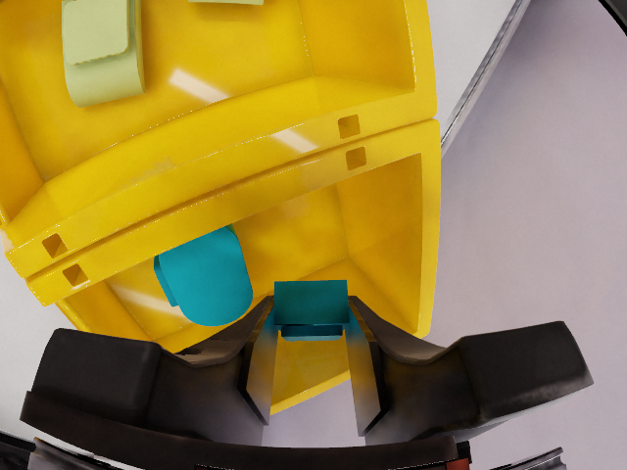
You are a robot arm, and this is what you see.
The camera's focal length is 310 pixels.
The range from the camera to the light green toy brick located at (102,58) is 9 cm.
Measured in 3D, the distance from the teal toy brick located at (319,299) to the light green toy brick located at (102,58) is 13 cm.
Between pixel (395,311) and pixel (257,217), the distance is 9 cm.
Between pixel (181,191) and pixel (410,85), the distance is 7 cm.
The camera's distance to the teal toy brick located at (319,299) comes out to 13 cm.
